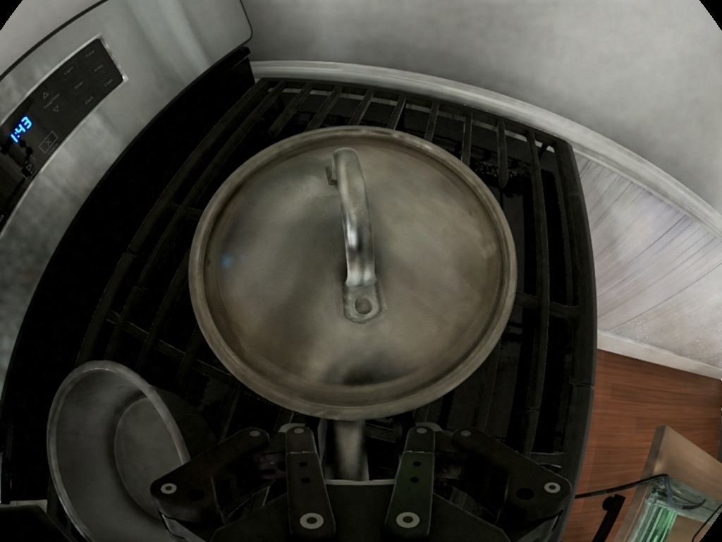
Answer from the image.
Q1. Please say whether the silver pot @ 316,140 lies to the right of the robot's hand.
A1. no

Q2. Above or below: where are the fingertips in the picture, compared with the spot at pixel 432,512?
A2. above

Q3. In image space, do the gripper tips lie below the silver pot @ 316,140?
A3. yes

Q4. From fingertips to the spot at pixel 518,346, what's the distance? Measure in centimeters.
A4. 22.4 centimeters

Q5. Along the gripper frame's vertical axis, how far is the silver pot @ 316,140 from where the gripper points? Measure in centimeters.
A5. 17.7 centimeters up

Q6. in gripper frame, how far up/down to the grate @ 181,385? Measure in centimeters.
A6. 1.8 centimeters down

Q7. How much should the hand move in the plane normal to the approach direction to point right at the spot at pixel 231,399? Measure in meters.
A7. 0.105 meters left and 0.022 meters down

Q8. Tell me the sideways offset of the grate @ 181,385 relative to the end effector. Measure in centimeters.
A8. 15.6 centimeters left

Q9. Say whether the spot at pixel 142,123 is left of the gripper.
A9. yes

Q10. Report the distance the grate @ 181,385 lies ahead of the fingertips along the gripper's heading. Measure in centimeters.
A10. 5.5 centimeters

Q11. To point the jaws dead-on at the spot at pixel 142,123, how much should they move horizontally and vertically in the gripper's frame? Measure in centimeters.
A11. 25.1 centimeters left and 25.2 centimeters up

